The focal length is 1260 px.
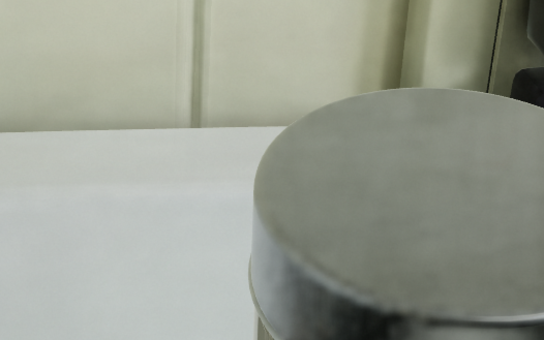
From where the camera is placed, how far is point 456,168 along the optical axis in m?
0.14

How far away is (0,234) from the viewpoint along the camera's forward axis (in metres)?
0.32

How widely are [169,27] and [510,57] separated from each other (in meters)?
0.10

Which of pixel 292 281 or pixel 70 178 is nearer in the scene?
pixel 292 281

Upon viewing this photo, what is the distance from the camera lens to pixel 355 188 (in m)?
0.14

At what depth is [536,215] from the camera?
0.14 meters

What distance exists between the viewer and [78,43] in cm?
35.6

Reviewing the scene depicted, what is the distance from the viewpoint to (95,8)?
0.35 meters

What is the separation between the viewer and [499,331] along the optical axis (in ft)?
0.40

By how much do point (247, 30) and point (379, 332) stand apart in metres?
0.24

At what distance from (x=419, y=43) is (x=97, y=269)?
11.6 centimetres

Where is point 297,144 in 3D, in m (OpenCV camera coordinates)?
(0.003, -0.003, 0.146)

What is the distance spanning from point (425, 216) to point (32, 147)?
21.4 cm

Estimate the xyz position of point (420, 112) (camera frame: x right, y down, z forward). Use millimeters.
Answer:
(18, -7, 152)

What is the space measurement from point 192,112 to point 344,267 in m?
0.25

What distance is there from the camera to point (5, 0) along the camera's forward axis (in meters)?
0.34

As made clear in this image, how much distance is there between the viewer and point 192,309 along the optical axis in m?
0.33

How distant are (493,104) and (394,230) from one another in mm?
30

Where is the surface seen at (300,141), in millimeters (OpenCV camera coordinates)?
(3, -3, 146)

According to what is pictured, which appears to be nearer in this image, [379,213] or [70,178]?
[379,213]
